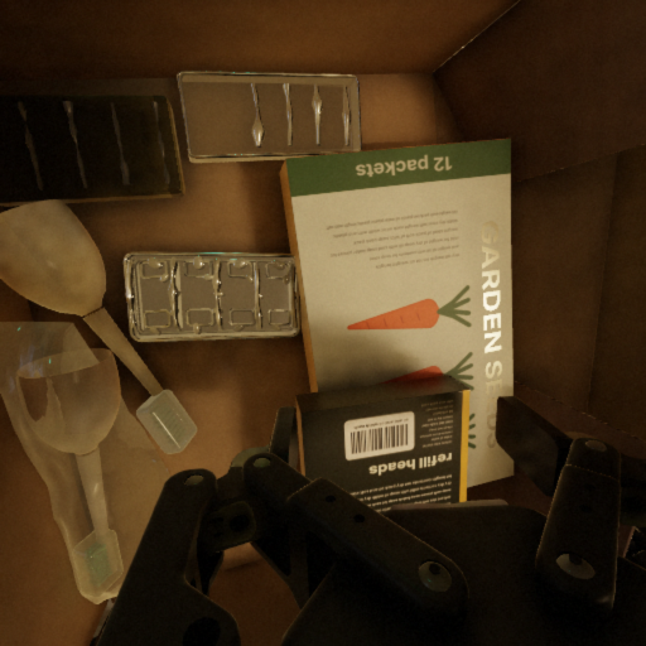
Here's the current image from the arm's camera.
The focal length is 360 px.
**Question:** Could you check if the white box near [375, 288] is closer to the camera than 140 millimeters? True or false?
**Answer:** False.

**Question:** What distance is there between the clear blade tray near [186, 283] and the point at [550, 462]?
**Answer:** 163 millimeters.

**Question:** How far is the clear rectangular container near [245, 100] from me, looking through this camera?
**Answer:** 167 millimeters.

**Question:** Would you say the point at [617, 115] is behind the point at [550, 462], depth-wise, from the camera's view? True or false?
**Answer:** True.

